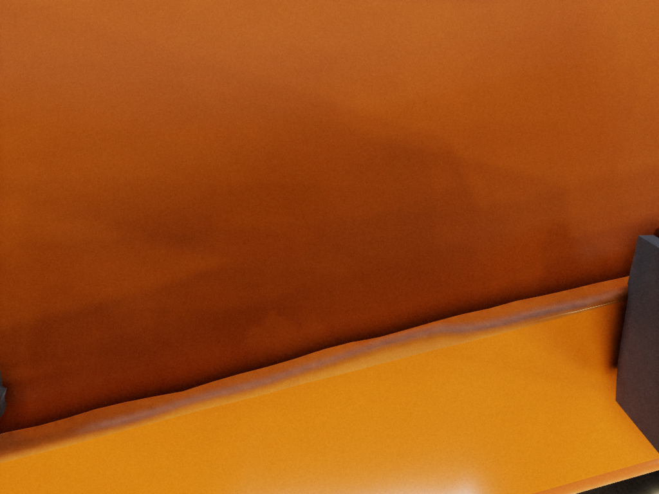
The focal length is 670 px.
depth at point (545, 59): 0.101 metres
sensor-to-point (620, 220) distance: 0.103 metres
point (167, 112) camera range: 0.097 metres
